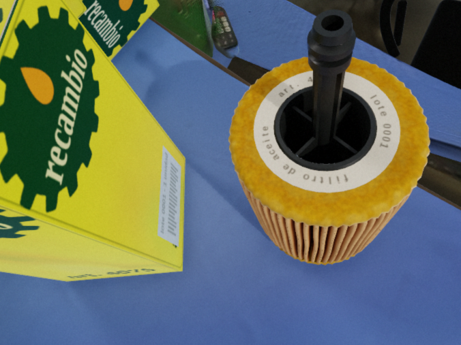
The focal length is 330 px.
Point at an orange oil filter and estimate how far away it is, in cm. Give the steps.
Pixel: (299, 133)
Opposite edges: (257, 219), (394, 76)
Size in pixels = sqrt((394 - 257)^2 + (219 - 76)^2) = 198 px
Real size: about 6.9 cm
Distance = focal length * real size / size in pixels = 330 * 6.9 / 198 = 11.5 cm
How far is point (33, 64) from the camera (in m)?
0.09
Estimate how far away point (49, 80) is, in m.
0.10
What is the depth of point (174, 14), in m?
0.80
